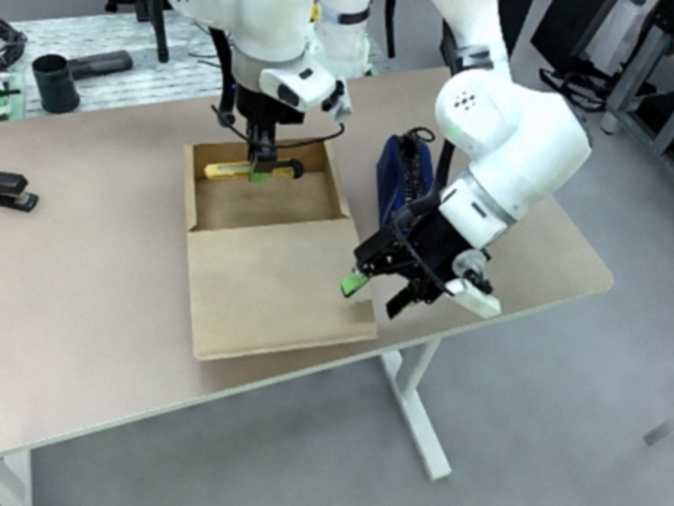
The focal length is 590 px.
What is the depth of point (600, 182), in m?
2.408
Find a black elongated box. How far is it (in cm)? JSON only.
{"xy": [115, 63], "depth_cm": 136.8}
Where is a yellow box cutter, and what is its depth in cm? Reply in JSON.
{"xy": [216, 170], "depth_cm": 86.4}
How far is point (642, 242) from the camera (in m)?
2.214
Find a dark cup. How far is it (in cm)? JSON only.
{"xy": [53, 87], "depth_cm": 123.3}
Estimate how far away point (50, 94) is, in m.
1.245
